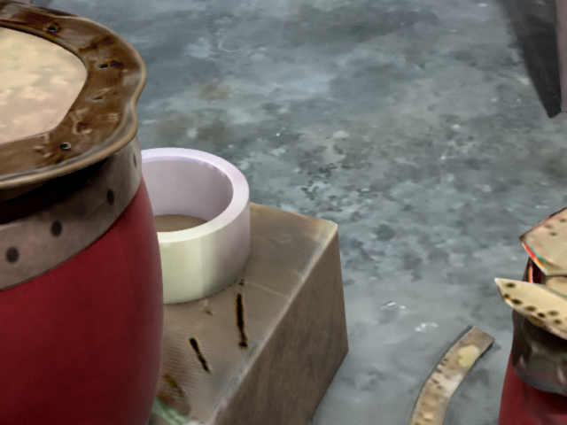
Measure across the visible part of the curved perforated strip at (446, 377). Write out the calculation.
Actual size ≈ 1.9 cm
Edge pixels: (434, 370), (458, 385)
Size in pixels = √((458 - 434)² + (385 - 370)²) = 28 px
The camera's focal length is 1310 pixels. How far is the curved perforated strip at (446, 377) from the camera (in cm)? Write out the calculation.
Depth = focal length × actual size / size in pixels = 1310 × 1.9 / 28 = 88.9 cm
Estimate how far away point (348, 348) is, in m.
0.878
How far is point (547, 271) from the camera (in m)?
0.577
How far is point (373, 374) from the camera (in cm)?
85.7
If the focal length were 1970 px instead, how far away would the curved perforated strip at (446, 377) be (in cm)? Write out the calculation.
Depth = focal length × actual size / size in pixels = 1970 × 1.9 / 28 = 133.7 cm
